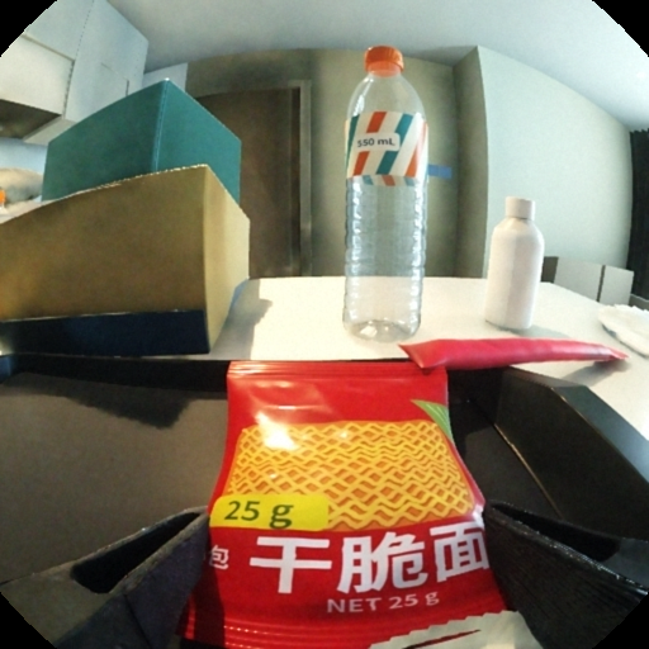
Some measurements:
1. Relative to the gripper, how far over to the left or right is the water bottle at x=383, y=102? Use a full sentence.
Centering the tool tip on the water bottle at x=383, y=102 calls for a sideways translation of 34mm to the right.
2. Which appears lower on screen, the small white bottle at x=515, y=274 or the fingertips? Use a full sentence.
In the photo, the fingertips appear lower than the small white bottle at x=515, y=274.
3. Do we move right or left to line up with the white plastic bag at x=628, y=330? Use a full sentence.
The white plastic bag at x=628, y=330 is positioned to the gripper's right.
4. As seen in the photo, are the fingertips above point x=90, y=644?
Yes.
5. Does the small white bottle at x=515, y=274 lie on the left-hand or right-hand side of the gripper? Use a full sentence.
With the gripper as reference, the small white bottle at x=515, y=274 sits to the right.
